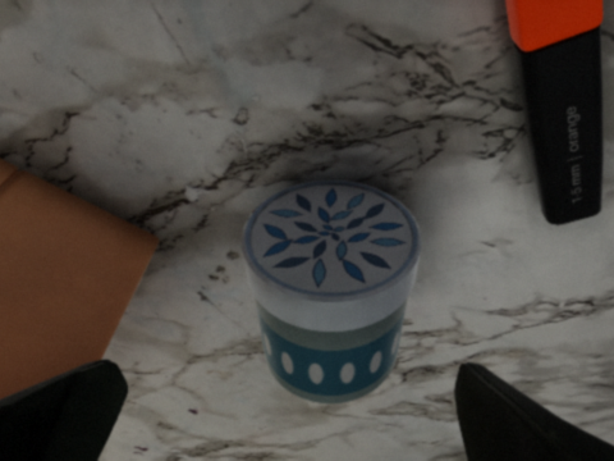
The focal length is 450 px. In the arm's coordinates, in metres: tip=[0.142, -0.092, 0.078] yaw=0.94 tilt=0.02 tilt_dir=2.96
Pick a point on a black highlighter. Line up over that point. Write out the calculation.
Black highlighter: pixel (572, 87)
Where the gripper would land: (312, 165)
Error right in the picture: about 0.086 m
Error up in the picture: about 0.038 m
Picture right, in the arm's axes = (cos(yaw), sin(yaw)) = (cos(0.94), sin(0.94)) = (0.590, 0.808)
Picture up, in the arm's axes = (-sin(yaw), cos(yaw)) = (-0.808, 0.590)
Move = error right * picture right + error up * picture up = 0.086 * (0.590, 0.808) + 0.038 * (-0.808, 0.590) = (0.020, 0.092) m
Target = tip + move = (0.142, -0.092) + (0.020, 0.092) = (0.162, 0.000) m
Distance to move = sqrt(0.020^2 + 0.092^2) = 0.094 m
Lined up already (within 0.02 m)? 0.094 >= 0.02, so no
